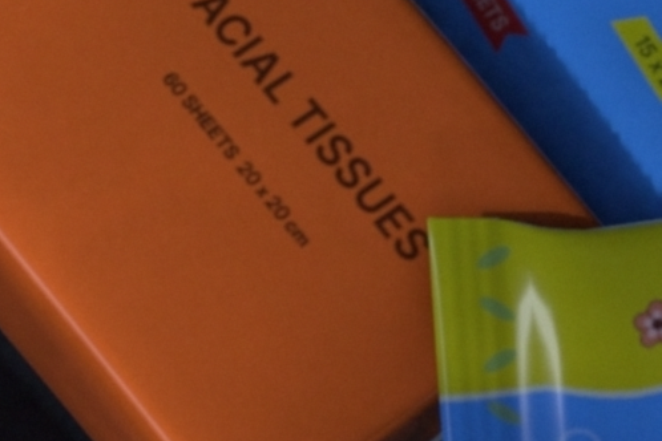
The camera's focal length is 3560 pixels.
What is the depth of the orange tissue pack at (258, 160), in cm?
63.5
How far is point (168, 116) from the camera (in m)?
0.624
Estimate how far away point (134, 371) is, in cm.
60.5
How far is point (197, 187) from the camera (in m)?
0.619
